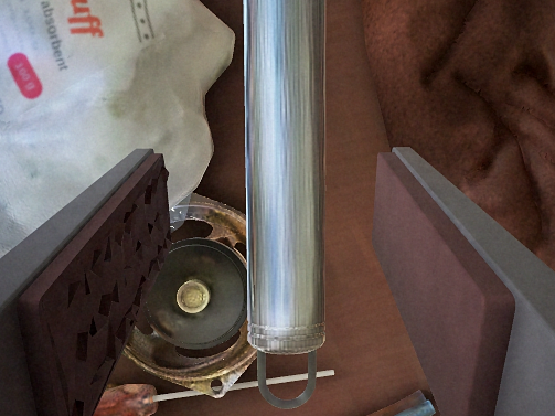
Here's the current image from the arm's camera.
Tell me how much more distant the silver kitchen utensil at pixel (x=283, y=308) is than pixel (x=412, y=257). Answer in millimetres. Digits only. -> 32
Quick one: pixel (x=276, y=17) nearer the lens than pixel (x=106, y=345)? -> no
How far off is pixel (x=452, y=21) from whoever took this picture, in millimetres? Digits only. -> 223
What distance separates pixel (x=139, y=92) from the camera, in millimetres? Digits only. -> 197
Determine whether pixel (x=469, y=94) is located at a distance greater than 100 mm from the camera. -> yes
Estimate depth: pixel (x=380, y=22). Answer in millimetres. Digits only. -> 229
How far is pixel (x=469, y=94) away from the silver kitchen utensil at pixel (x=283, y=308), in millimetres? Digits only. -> 159
